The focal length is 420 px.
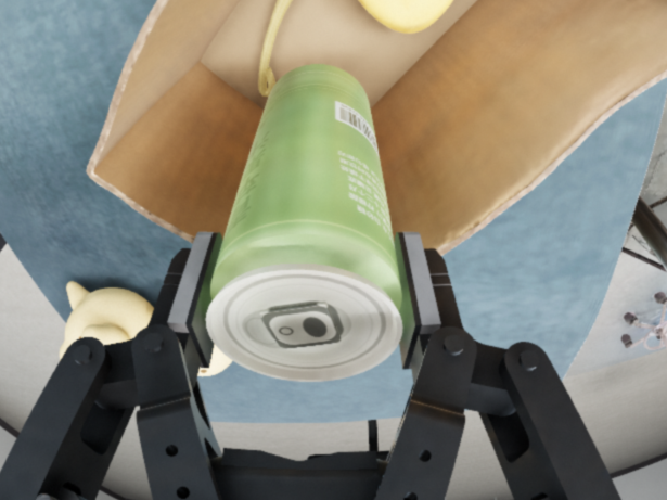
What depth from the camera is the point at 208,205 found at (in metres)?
0.20

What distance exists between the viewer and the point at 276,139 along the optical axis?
0.465ft

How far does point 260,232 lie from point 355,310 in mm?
31

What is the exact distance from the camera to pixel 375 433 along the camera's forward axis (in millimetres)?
1382

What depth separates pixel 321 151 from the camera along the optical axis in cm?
13.1

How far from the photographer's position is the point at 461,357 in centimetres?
9.4

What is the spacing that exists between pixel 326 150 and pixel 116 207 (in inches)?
12.25

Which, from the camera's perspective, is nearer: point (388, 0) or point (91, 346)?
point (91, 346)

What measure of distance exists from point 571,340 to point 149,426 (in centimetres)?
58.0

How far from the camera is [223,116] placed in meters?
0.25

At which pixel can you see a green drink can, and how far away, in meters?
[289,265], 0.096 meters

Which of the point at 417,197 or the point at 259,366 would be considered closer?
the point at 259,366

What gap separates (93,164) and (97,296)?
0.29m

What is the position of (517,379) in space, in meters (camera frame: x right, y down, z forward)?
(0.042, 0.031, 0.089)

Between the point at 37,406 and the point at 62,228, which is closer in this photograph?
the point at 37,406

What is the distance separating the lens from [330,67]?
0.630 ft

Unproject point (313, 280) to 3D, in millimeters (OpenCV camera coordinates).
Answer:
(-5, 7, 100)

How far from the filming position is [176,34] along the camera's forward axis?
0.15m
